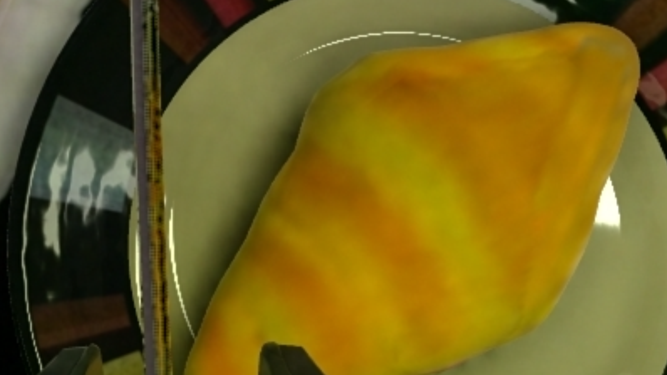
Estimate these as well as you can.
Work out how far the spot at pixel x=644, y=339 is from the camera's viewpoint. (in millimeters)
Approximately 323 millimeters.
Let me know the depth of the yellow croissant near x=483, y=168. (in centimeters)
Approximately 27.4 centimeters.
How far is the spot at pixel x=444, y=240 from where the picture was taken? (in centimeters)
Approximately 27.3 centimeters.
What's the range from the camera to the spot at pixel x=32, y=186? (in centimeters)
Approximately 29.4 centimeters.
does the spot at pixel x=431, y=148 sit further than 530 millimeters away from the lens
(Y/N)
N.
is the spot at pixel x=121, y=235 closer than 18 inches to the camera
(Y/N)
Y.
